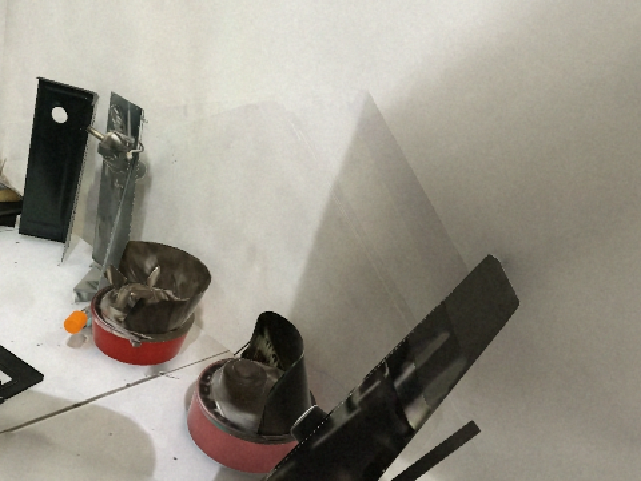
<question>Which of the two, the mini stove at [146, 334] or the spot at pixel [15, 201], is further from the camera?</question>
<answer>The spot at pixel [15, 201], by depth.</answer>
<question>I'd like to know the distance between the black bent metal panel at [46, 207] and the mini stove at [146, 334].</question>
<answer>Estimated: 33.0 cm.</answer>
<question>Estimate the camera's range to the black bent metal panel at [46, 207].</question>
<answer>I'd estimate 90.2 cm.</answer>
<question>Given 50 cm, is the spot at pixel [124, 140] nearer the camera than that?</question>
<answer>No</answer>
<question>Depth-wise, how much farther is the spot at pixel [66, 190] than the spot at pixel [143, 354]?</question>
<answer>By about 18.4 cm.</answer>
